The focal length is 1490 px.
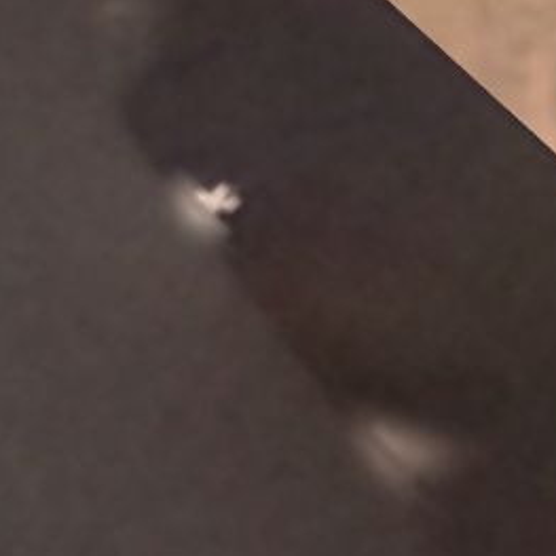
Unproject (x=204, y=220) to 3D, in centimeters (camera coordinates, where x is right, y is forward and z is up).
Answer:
(-1.2, 23.7, 0.9)

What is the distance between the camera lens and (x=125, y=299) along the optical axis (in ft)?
0.769

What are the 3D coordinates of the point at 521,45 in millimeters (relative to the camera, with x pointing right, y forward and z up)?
(77, 470, 73)

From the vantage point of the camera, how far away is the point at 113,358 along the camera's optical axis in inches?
9.13

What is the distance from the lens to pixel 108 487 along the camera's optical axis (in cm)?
22.6

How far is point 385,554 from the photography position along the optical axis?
0.723 feet

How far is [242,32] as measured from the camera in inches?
9.69

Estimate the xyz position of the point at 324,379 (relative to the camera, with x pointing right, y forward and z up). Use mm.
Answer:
(7, 229, -16)

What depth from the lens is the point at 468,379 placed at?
227 mm

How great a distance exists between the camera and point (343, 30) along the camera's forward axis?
0.245 meters

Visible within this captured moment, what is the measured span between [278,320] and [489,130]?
0.046m

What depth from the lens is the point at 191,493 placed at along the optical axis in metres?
0.225

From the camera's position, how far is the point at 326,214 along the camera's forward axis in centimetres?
23.6
